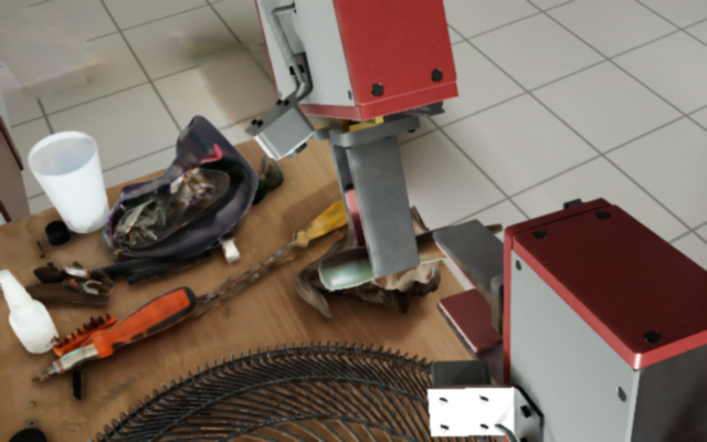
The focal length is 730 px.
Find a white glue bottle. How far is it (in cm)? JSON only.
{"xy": [39, 322], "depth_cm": 77.9}
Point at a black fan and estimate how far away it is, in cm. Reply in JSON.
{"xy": [229, 390], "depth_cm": 67.7}
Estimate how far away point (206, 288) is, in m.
0.870
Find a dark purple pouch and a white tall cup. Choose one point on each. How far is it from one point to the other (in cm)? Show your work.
Dark purple pouch: pixel (206, 232), depth ≈ 87.9 cm
White tall cup: pixel (72, 157), depth ≈ 91.9 cm
Gap across the image ≈ 19.9 cm
Depth gap = 91.9 - 87.9 = 4.0 cm
Total distance = √(gap across the image² + depth gap²) = √(19.9² + 4.0²) = 20.3 cm
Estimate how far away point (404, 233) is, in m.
0.369
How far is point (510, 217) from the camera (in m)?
2.024
